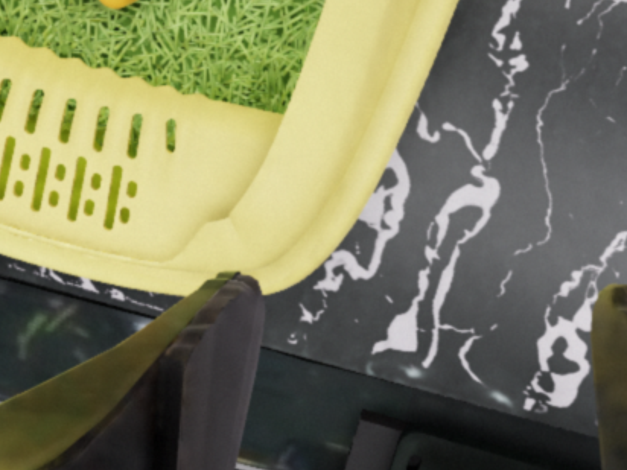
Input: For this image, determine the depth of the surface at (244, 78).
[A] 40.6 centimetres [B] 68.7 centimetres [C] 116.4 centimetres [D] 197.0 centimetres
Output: [A] 40.6 centimetres
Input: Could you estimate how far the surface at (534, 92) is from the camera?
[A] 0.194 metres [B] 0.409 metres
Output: [B] 0.409 metres
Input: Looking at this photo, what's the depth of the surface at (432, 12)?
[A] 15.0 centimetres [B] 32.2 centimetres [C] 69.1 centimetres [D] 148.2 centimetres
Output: [B] 32.2 centimetres
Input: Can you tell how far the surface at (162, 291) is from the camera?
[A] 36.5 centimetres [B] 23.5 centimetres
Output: [A] 36.5 centimetres
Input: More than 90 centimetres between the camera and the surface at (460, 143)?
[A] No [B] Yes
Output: [A] No
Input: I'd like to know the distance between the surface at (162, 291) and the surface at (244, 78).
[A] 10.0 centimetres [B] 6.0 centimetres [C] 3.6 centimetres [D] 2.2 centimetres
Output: [A] 10.0 centimetres
